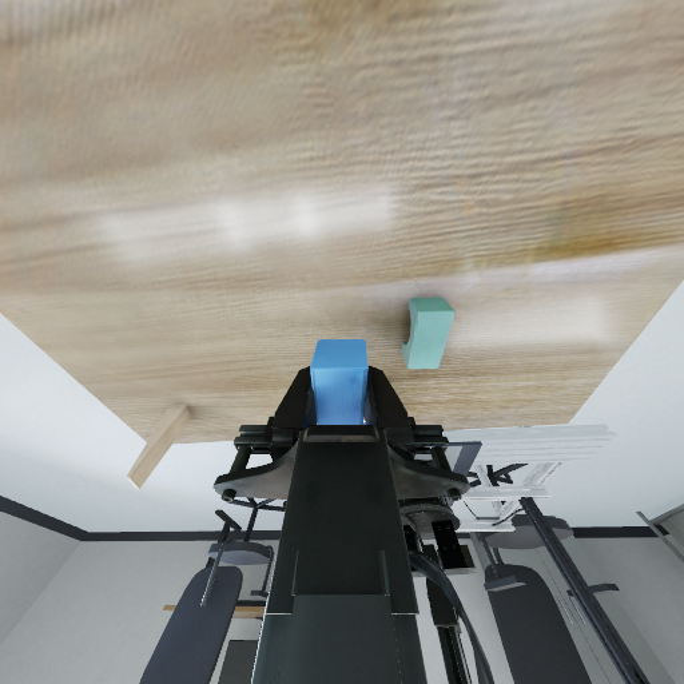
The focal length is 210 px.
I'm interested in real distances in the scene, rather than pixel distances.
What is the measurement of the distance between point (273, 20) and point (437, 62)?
0.091 meters

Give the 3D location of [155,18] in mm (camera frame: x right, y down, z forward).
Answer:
(-98, -171, 108)

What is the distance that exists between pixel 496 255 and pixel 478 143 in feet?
0.257

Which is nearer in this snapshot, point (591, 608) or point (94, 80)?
point (94, 80)

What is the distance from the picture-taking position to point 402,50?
11.3 centimetres

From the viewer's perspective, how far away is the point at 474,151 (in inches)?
5.30

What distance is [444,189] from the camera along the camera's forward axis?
0.146m

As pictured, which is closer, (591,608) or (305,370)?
(305,370)

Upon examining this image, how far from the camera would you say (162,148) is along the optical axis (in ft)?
0.448

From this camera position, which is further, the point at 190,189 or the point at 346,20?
the point at 190,189

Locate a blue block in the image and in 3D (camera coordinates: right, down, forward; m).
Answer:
[330, 384], at (-0.006, 0.022, 0.109)

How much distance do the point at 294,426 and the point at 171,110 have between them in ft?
0.665

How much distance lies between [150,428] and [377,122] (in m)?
0.452

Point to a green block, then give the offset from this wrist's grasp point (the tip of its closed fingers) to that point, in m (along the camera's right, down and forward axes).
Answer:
[428, 322], offset (0.073, -0.042, 0.032)

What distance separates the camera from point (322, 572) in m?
0.042

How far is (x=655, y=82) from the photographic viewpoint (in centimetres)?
11.7

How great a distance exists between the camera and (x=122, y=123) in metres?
0.130

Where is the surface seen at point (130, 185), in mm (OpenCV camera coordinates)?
(-152, -113, 148)

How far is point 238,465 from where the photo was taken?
0.295 feet
